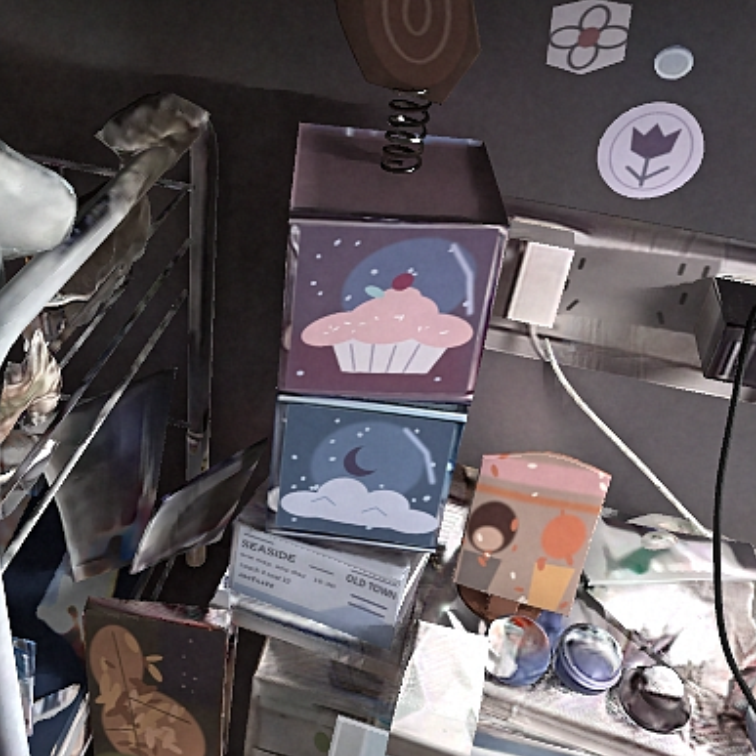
Would the blue storage cube at (354, 458) make it through a 3.5 cm-wide passage? Return a boolean.
false
Depth of the blue storage cube at (354, 458) from the viewer? Roughly is fine.
42 cm
In this image, which is closer: the mauve storage cube at (436, 204) or the pale blue-grey box at (362, 602)?
the mauve storage cube
